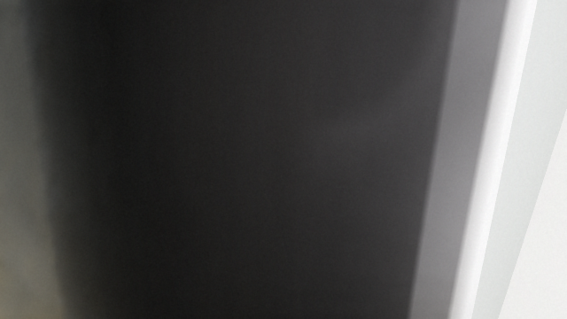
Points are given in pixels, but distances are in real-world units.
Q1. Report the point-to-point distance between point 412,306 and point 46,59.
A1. 42 millimetres.

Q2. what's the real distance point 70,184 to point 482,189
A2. 43 millimetres.

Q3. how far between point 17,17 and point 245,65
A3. 21 millimetres.

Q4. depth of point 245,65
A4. 48 millimetres.

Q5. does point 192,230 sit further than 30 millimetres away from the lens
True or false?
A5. True.

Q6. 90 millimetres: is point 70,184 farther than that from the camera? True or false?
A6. False.

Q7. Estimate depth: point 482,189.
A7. 70 millimetres.

